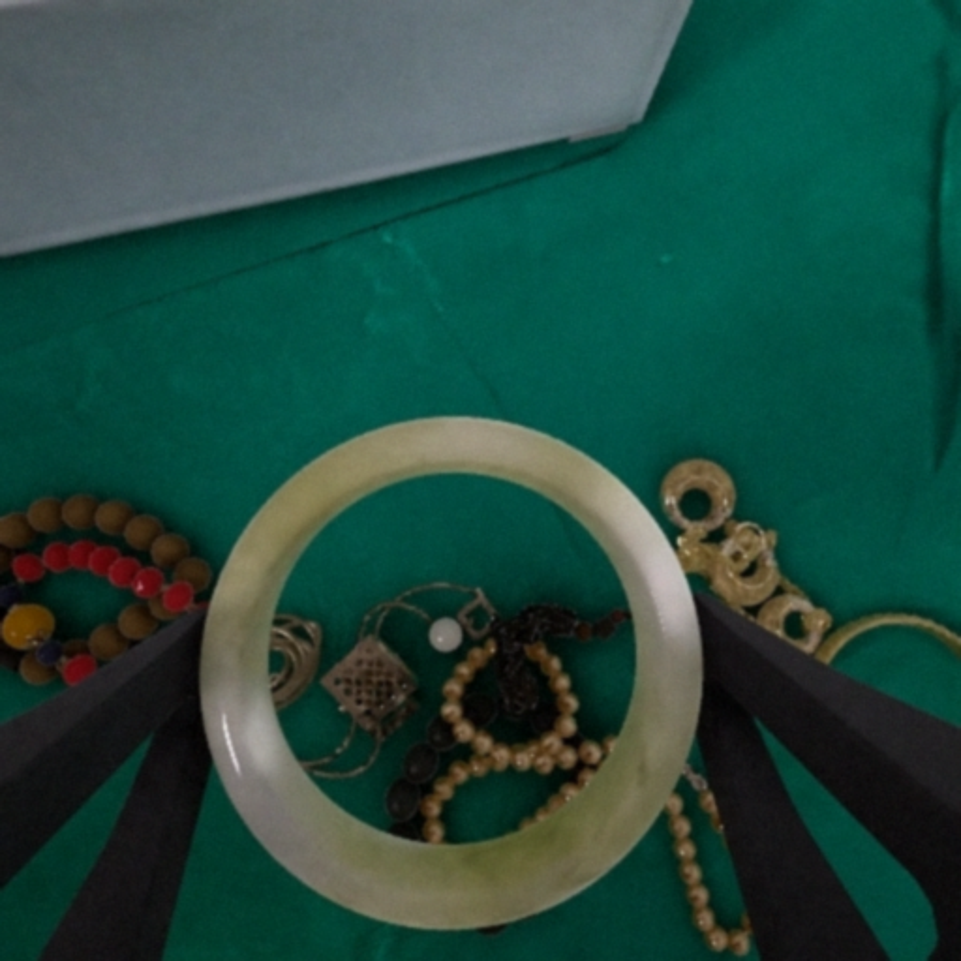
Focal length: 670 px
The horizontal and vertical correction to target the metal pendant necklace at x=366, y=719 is 31 mm left and 100 mm down.
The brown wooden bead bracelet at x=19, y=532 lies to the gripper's left.
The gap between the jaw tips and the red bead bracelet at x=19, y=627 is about 177 mm.
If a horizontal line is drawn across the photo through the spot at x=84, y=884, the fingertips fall above it.
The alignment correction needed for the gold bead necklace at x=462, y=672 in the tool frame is 1 mm right and 89 mm down.
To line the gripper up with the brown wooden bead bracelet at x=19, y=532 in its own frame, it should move 150 mm left and 50 mm down.
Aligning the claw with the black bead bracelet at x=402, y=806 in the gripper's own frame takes 19 mm left and 120 mm down.
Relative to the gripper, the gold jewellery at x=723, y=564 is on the right.
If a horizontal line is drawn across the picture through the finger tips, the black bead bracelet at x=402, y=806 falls below it.
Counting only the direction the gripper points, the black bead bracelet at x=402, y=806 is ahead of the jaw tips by 49 mm.
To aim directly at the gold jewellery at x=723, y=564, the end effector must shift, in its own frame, down.
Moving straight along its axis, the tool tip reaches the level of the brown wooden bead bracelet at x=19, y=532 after 108 mm.
